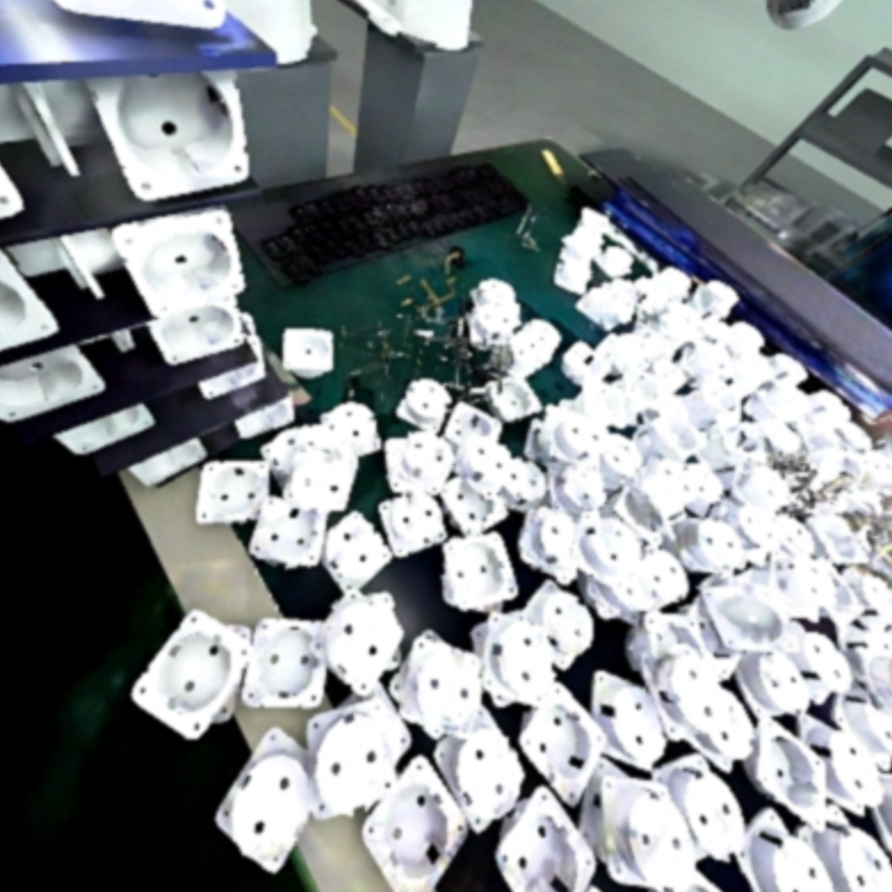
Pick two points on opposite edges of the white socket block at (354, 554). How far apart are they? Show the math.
Real size ≈ 4.4 cm
Endpoints: (334, 527), (371, 576)
Size in the image = √((371 - 334)² + (576 - 527)²) = 61 px
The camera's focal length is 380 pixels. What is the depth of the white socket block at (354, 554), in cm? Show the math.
Depth = focal length · real size / size in the image = 380 · 4.4 / 61 = 27.4 cm
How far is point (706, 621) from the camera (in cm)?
32.4
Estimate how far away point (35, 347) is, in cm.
16.3
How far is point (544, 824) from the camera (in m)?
0.236
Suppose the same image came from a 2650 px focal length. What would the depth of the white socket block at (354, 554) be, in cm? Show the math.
Depth = focal length · real size / size in the image = 2650 · 4.4 / 61 = 191.1 cm
